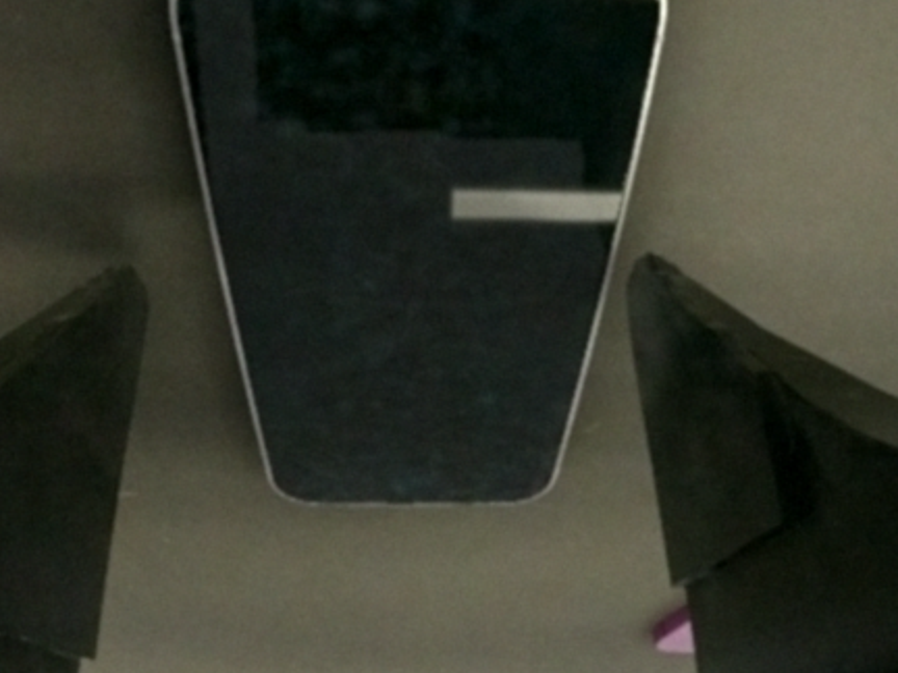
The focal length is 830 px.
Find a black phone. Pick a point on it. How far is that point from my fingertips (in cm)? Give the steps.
Where the fingertips would meet: pixel (377, 246), depth ≈ 13.9 cm
Black phone: pixel (333, 125), depth ≈ 12.3 cm
Forward = object depth - fingertip depth = 12.3 - 13.9 = -1.6 cm
Right of the fingertips ≈ -0.6 cm
Down from the fingertips ≈ -1.7 cm
Straight-line distance = sqrt(forward^2 + right^2 + down^2) = sqrt((-1.6)^2 + (-0.6)^2 + (-1.7)^2) = 2.4 cm
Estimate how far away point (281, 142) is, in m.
0.126
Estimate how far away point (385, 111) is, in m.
0.121
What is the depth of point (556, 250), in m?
0.142
